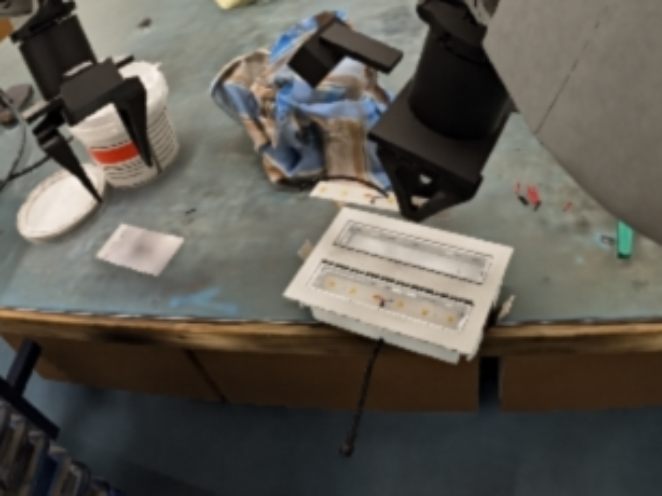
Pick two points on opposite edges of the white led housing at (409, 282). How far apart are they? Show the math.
Actual size ≈ 17.7 cm
Endpoints: (302, 250), (506, 312)
Size in pixels = √((506 − 302)² + (312 − 250)²) = 213 px
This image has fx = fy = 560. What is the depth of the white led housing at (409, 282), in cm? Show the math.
Distance = focal length × actual size ÷ size in pixels = 560 × 17.7 ÷ 213 = 46.5 cm
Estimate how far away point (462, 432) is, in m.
1.19
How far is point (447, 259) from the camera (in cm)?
45.1
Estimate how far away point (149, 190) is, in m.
0.59
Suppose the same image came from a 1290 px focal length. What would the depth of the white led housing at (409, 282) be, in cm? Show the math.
Distance = focal length × actual size ÷ size in pixels = 1290 × 17.7 ÷ 213 = 107.2 cm
